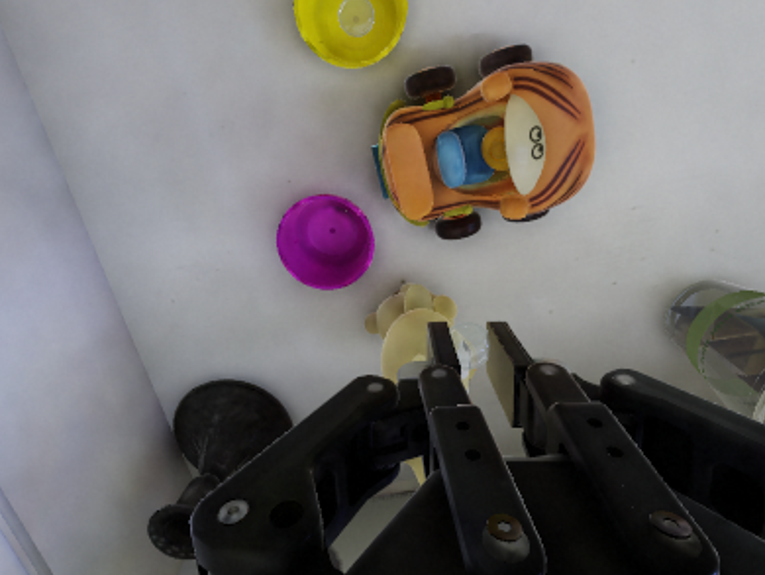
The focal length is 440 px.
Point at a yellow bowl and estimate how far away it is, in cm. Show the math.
Location: (314, 0)
Opposite edges: (292, 3), (407, 3)
Size in the image = 407 - 292 = 115 px
Actual size: about 5.9 cm
Depth = focal length * actual size / size in the image = 440 * 5.9 / 115 = 22.6 cm
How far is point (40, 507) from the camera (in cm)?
23.3
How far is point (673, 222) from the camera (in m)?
0.290
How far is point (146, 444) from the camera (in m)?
0.320
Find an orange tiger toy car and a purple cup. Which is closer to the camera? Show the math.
Orange tiger toy car: at (544, 132), depth: about 21.7 cm
Purple cup: at (340, 228), depth: about 29.4 cm
Compare the depths: 21.7 < 29.4
Answer: orange tiger toy car
